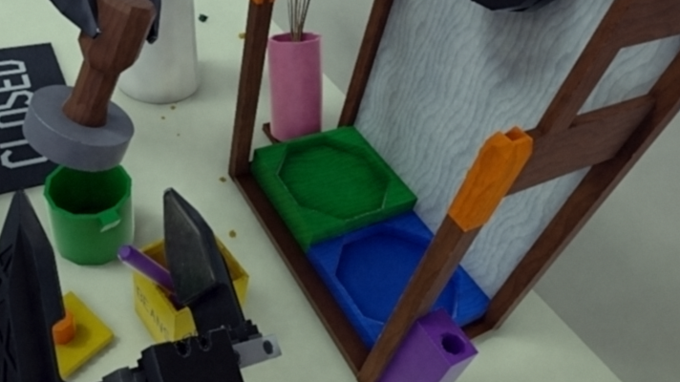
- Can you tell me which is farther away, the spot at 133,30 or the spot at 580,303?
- the spot at 580,303
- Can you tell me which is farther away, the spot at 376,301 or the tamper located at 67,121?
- the spot at 376,301
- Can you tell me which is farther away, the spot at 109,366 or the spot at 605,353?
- the spot at 605,353
